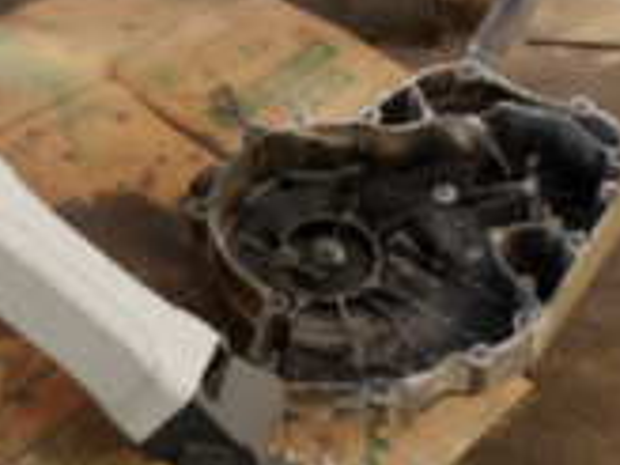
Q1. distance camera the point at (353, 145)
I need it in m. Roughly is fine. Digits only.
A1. 1.7

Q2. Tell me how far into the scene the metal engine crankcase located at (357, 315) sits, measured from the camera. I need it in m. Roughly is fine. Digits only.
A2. 1.6

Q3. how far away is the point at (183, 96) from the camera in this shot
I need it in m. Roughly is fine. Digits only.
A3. 1.9

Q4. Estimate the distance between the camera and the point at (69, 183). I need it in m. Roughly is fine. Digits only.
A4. 1.7

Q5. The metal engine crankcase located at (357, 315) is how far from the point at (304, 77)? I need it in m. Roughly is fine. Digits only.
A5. 0.4

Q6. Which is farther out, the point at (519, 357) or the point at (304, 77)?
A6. point at (304, 77)

